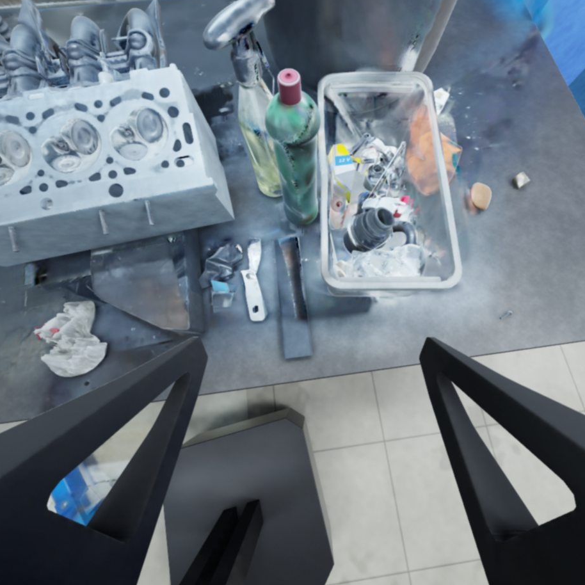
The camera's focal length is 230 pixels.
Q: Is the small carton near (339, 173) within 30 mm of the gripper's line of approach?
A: no
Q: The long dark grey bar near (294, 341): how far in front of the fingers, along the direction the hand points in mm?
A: 212 mm
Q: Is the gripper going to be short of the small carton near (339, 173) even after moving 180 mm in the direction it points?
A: yes
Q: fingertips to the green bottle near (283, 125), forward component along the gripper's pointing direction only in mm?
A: 269 mm
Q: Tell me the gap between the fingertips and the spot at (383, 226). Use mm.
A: 316 mm
